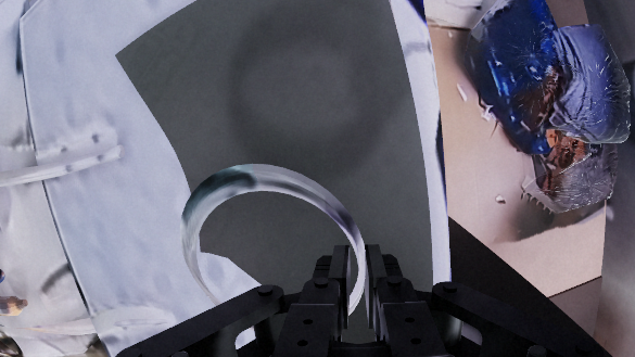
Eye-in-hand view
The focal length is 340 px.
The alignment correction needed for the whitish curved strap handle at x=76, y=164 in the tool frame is 19cm left and 5cm up.
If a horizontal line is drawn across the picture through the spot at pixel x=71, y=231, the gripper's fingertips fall below it.
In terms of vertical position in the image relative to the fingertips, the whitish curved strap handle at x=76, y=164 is further up.
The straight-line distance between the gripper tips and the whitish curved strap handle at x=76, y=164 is 20cm.
